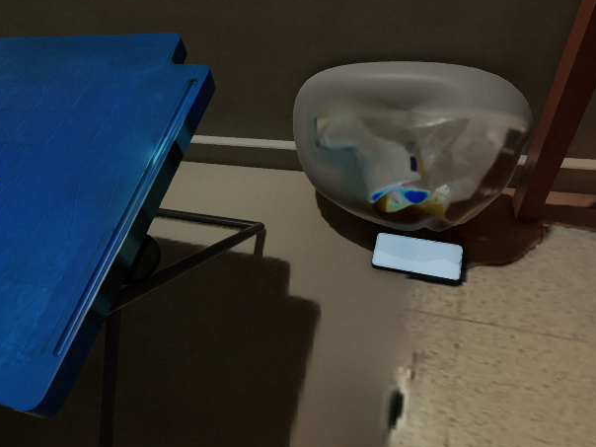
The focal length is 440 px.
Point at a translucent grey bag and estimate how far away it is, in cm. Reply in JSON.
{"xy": [389, 165], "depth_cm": 69.5}
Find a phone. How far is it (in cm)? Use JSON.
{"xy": [433, 253], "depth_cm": 82.2}
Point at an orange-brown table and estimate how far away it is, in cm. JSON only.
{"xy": [556, 133], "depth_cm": 65.6}
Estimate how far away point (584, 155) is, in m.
0.79
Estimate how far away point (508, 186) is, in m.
0.88
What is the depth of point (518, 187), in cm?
81.7
